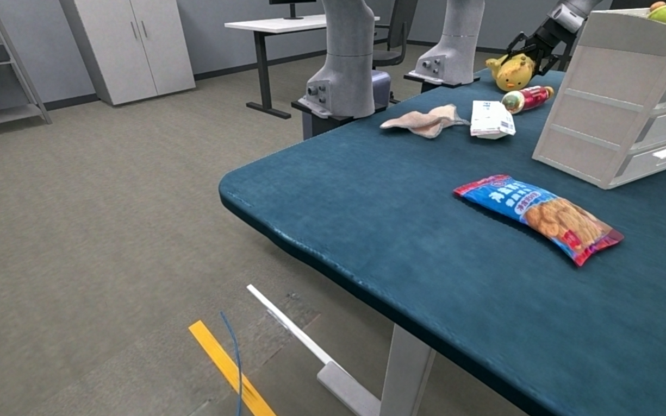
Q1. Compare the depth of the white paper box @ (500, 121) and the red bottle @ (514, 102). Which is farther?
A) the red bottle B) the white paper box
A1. A) the red bottle

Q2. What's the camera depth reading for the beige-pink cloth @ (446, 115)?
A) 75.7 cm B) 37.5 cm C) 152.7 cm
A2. A) 75.7 cm

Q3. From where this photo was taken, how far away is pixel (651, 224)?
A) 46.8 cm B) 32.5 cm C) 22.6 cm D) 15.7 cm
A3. A) 46.8 cm

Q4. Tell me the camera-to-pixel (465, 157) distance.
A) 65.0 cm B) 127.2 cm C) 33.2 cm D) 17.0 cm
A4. A) 65.0 cm

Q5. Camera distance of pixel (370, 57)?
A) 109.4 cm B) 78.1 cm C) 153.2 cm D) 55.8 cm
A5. B) 78.1 cm

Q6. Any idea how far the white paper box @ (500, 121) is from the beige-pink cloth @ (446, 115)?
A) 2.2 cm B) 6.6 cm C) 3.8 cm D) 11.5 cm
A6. D) 11.5 cm

